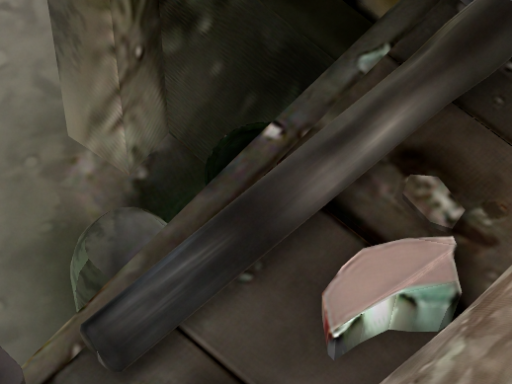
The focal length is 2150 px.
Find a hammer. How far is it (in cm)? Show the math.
Location: (294, 181)
Edge pixels: (285, 158), (325, 204)
Size in pixels = sqrt((325 - 285)^2 + (204 - 158)^2) = 61 px
Physical size ≈ 2.7 cm
Distance = focal length * physical size / size in pixels = 2150 * 2.7 / 61 = 95.2 cm
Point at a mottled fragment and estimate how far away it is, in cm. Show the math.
Location: (419, 198)
Edge pixels: (409, 176), (454, 224)
Size in pixels = sqrt((454 - 409)^2 + (224 - 176)^2) = 66 px
Physical size ≈ 3.1 cm
Distance = focal length * physical size / size in pixels = 2150 * 3.1 / 66 = 101.0 cm
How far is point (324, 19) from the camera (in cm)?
156.2
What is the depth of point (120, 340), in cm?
93.3
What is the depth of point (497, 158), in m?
0.998
